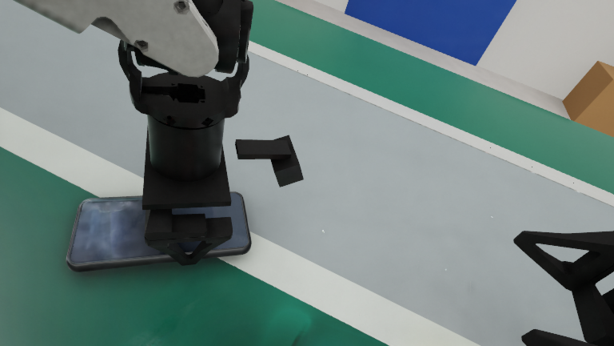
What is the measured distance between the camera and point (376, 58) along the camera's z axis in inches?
33.70

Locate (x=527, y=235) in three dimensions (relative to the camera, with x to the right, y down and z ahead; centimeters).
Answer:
(18.8, 5.4, 29.4)

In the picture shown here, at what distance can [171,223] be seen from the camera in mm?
272

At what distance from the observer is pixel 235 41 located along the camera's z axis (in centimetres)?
20.6

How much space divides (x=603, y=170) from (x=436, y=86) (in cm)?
38.6

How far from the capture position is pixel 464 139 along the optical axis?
66.7cm

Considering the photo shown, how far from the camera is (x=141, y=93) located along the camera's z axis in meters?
0.241

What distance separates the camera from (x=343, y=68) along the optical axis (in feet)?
2.510

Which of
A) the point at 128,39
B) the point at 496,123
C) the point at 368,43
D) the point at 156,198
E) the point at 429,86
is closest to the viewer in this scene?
the point at 128,39

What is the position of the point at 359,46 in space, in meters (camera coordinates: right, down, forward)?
(0.134, -0.322, 0.882)

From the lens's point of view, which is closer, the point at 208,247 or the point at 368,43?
the point at 208,247

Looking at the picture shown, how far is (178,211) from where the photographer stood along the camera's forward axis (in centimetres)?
36.5

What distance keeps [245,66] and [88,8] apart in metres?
0.115

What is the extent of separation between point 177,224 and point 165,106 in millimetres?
95

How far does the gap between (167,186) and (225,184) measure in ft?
0.146

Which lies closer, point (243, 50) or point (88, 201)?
point (243, 50)

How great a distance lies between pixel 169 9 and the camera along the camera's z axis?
0.558 feet

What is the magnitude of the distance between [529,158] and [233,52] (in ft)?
2.230

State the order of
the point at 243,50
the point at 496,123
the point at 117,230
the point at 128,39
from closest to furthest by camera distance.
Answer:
the point at 128,39 < the point at 243,50 < the point at 117,230 < the point at 496,123

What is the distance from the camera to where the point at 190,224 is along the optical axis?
278mm

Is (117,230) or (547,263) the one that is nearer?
(547,263)

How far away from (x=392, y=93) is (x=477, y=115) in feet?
0.665

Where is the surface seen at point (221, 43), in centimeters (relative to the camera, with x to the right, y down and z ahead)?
(-5.1, -7.7, 20.5)
